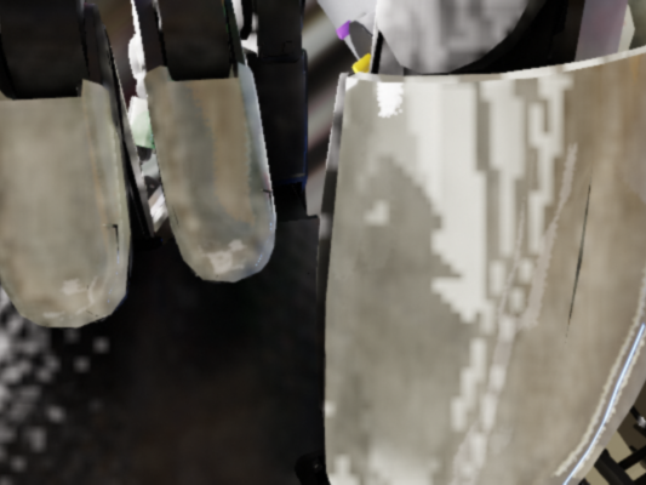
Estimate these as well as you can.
pixel (645,108) depth (from camera): 1.1 inches
range to pixel (24,75): 2.4 inches
pixel (194,56) distance from viewpoint: 2.8 inches
depth of pixel (101,412): 2.9 inches
pixel (223,466) depth estimate: 2.8 inches
pixel (158,466) distance from viewpoint: 2.7 inches
sensor-to-pixel (219,69) distance: 2.8 inches
